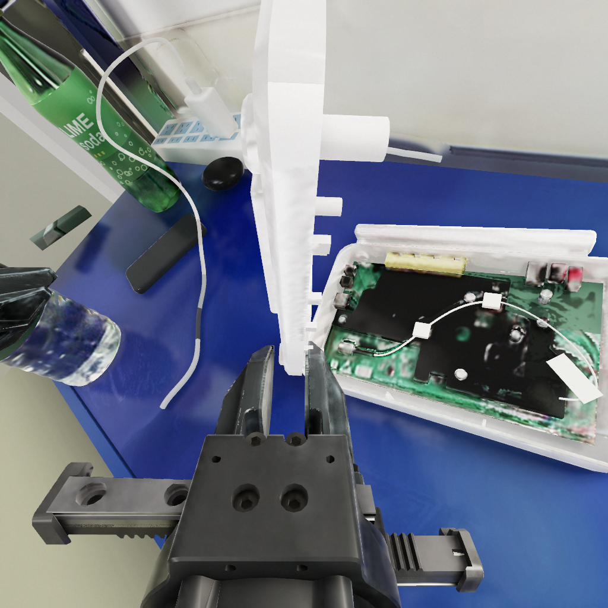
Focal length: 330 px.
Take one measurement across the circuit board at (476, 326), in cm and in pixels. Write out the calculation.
Actual span: about 9.6 cm
Edges: (454, 407), (492, 273)
Span in pixels = sqrt((492 - 454)^2 + (407 - 273)^2) = 139 px
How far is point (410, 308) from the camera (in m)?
0.236
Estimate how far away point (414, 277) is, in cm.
24.6
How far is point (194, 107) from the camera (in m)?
0.392
